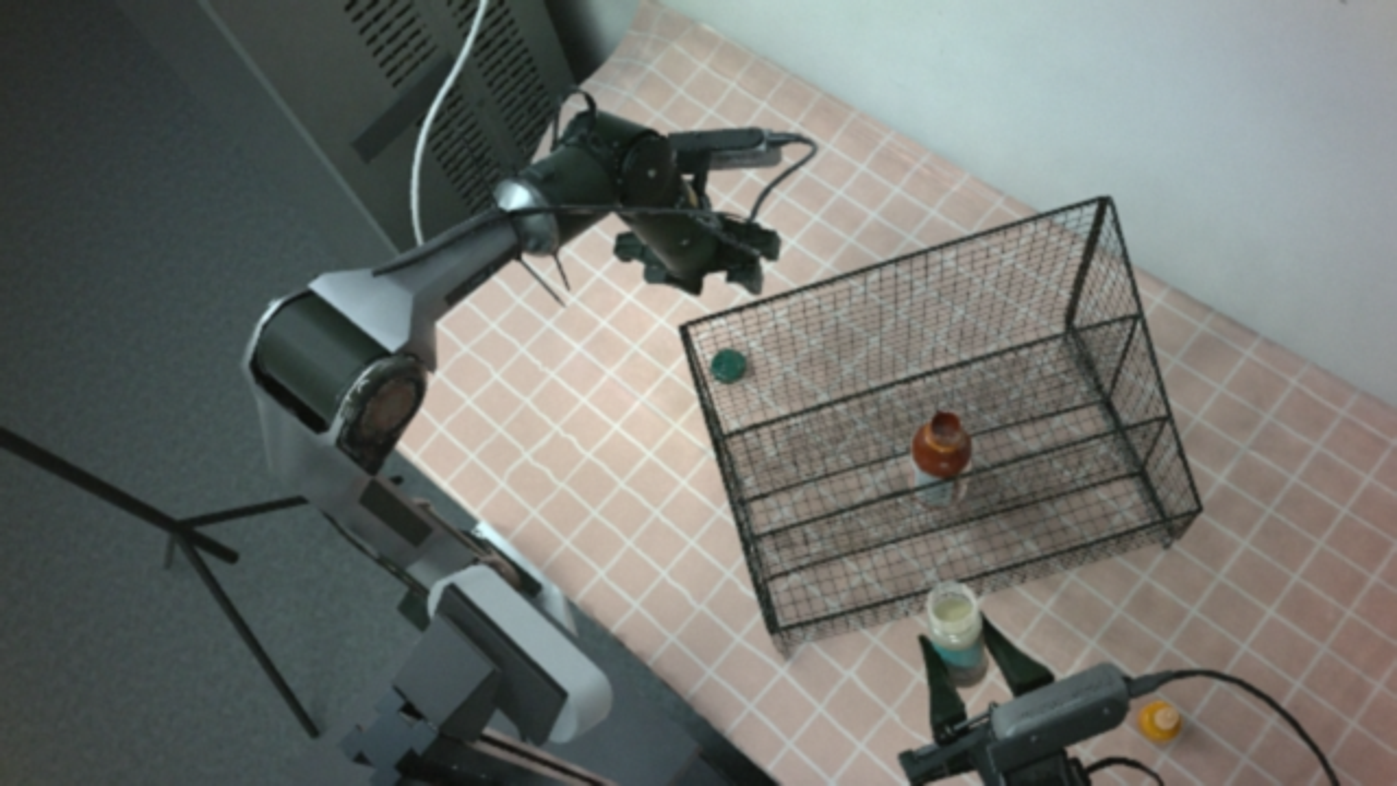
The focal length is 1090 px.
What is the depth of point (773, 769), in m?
0.94
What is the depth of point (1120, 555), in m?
0.97
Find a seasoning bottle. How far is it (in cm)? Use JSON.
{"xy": [965, 656], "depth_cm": 75.3}
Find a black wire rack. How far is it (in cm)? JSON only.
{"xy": [686, 339], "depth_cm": 86.1}
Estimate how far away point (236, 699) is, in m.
1.84
